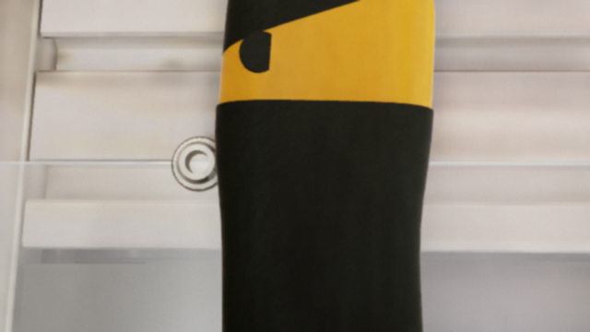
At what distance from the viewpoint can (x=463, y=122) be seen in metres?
0.119

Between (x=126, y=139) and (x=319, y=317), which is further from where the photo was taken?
(x=126, y=139)

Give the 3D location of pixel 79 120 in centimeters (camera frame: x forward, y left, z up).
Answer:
(12.1, 4.9, 1.0)

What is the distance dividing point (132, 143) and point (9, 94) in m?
0.031

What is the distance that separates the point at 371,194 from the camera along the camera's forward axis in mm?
90

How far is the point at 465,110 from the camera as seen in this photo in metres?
0.119

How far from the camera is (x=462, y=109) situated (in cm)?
11.9

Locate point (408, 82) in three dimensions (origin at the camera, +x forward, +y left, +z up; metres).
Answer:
(0.094, -0.020, 0.015)

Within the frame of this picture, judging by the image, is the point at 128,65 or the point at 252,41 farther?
the point at 128,65

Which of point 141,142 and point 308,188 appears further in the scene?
point 141,142

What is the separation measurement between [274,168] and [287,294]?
0.021m

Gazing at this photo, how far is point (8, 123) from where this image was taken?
0.121 m

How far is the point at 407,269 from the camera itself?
3.53 inches

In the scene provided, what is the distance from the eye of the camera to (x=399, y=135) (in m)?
0.092

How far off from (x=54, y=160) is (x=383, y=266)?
0.078m

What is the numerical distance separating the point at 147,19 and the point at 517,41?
8.9 centimetres

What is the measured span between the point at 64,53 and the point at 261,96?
0.217 feet

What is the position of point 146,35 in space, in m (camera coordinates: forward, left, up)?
(0.124, 0.035, 0.030)

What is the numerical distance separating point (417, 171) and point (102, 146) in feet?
0.229

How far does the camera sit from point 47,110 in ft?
0.398

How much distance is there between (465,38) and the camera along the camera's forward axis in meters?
0.129
